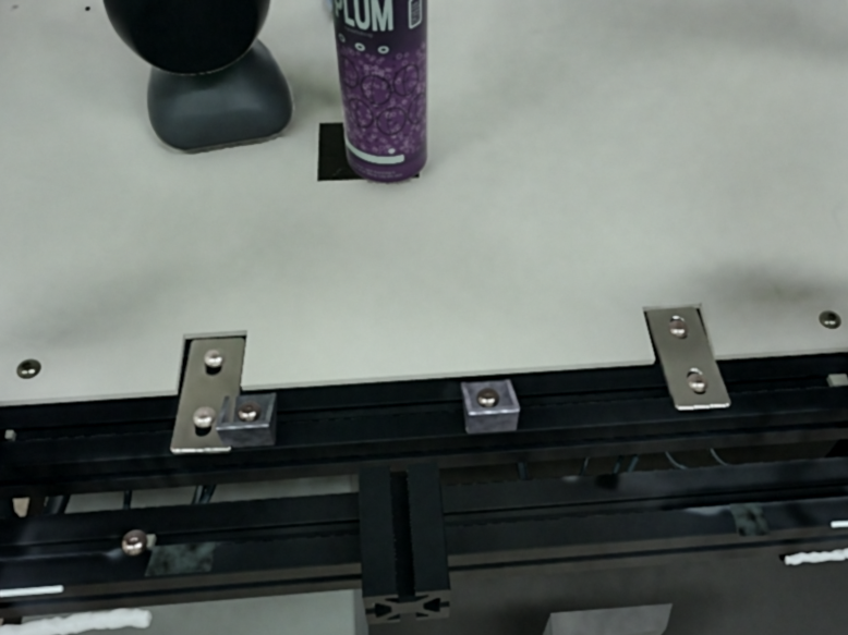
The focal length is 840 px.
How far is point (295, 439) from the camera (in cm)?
46.6
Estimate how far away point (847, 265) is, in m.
0.55
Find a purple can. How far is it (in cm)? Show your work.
Pixel: (400, 73)
Endpoints: (340, 91), (428, 91)
Span in the image = 428 - 340 = 88 px
Real span ≈ 5.6 cm
Depth = focal length · real span / span in the image = 840 · 5.6 / 88 = 53.5 cm
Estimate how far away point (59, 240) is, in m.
0.54
